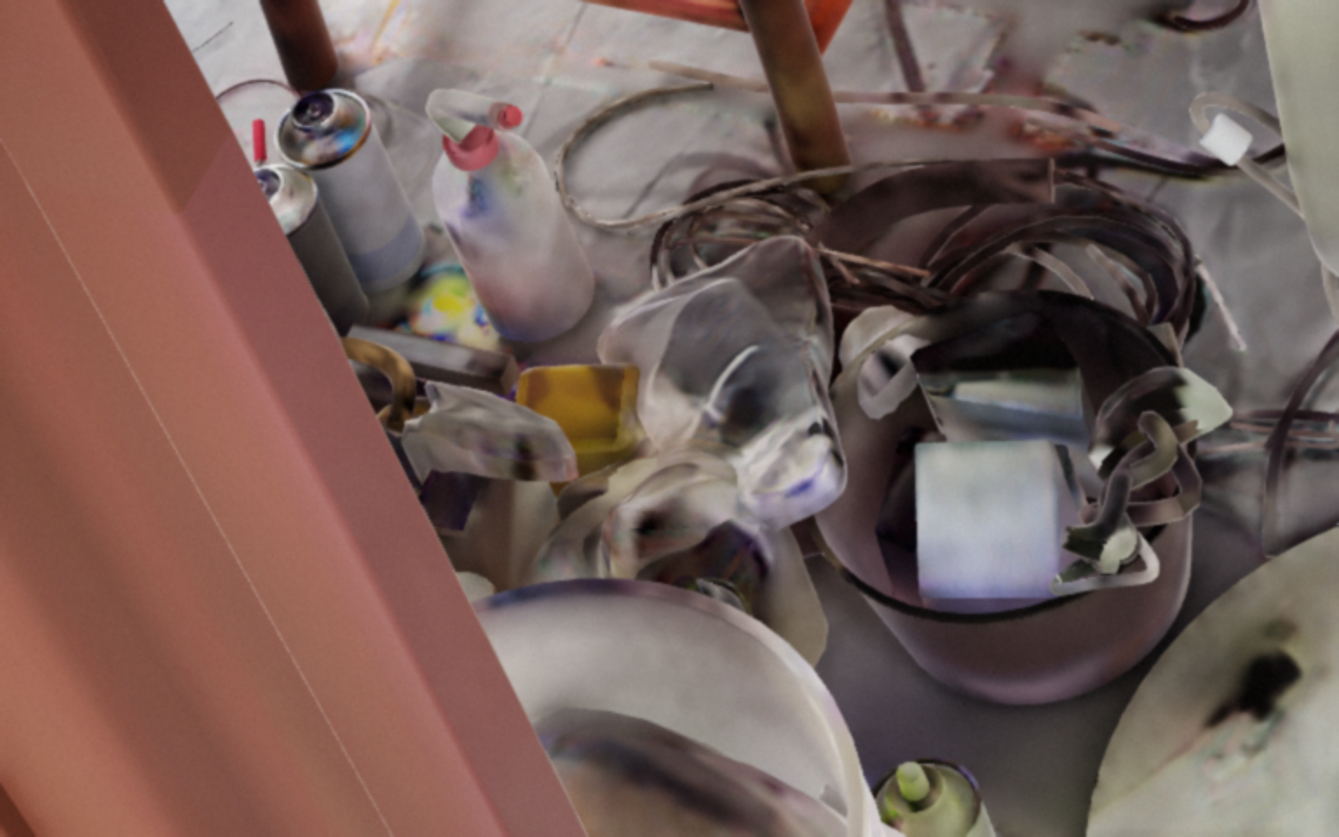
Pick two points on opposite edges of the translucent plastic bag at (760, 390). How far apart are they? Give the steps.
Actual span ≈ 11.6 cm
Edges: (654, 443), (833, 354)
Apparent span = √((833 − 654)² + (443 − 354)²) = 200 px
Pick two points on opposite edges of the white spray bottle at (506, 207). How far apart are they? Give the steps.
Actual span ≈ 7.0 cm
Edges: (448, 234), (554, 187)
Apparent span = √((554 − 448)² + (234 − 187)²) = 116 px
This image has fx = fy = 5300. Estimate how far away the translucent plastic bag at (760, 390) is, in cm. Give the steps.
Distance from the camera = focal length × actual span ÷ apparent span = 5300 × 11.6 ÷ 200 = 307.4 cm
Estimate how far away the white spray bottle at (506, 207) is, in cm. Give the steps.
Distance from the camera = focal length × actual span ÷ apparent span = 5300 × 7.0 ÷ 116 = 319.8 cm
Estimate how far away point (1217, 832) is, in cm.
290.7
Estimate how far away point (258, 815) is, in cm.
222.0
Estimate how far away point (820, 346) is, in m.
3.06
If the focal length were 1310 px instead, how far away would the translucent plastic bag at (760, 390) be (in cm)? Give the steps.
Distance from the camera = focal length × actual span ÷ apparent span = 1310 × 11.6 ÷ 200 = 76.0 cm
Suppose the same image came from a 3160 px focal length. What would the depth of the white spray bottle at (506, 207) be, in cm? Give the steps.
Distance from the camera = focal length × actual span ÷ apparent span = 3160 × 7.0 ÷ 116 = 190.7 cm
